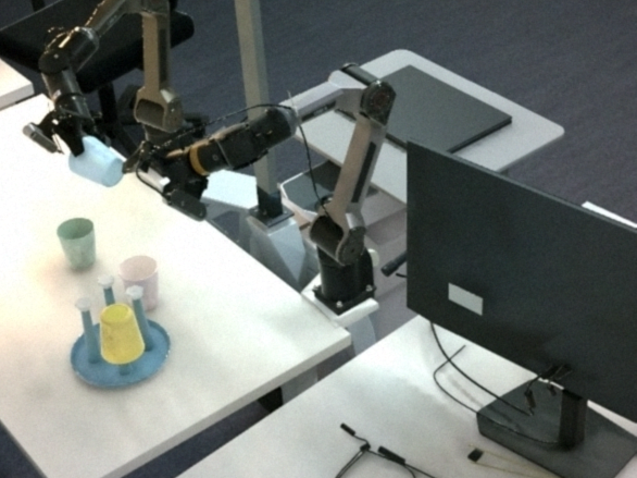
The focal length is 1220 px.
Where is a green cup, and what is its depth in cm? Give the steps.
Position in the image: (76, 245)
Opposite edges: (76, 217), (76, 268)
Size in the image = 268 − 217 = 51 px
Real size ≈ 10.2 cm
Depth = focal length × real size / size in the image = 1220 × 10.2 / 51 = 244.0 cm
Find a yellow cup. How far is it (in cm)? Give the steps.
Position in the image: (117, 350)
Opposite edges: (119, 303), (123, 363)
Size in the image = √((123 − 119)² + (363 − 303)²) = 60 px
Real size ≈ 10.3 cm
Depth = focal length × real size / size in the image = 1220 × 10.3 / 60 = 209.4 cm
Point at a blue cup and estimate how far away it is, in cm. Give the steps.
Position in the image: (97, 163)
Opposite edges: (81, 153), (118, 182)
Size in the image = √((118 − 81)² + (182 − 153)²) = 47 px
Real size ≈ 8.3 cm
Depth = focal length × real size / size in the image = 1220 × 8.3 / 47 = 215.4 cm
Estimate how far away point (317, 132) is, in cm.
263.3
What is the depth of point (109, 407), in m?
2.113
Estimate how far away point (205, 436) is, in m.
3.073
